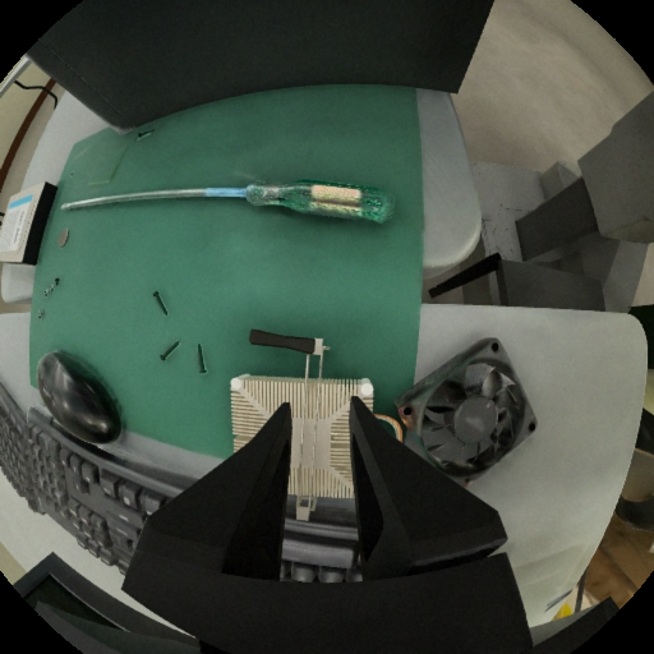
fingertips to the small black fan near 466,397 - 9 cm
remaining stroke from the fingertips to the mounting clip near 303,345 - 3 cm
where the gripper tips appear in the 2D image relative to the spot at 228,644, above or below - above
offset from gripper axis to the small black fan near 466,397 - 8 cm right, 2 cm down
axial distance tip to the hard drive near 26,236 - 12 cm
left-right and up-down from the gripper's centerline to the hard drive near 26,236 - 34 cm left, 9 cm up
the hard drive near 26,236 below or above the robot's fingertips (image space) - above
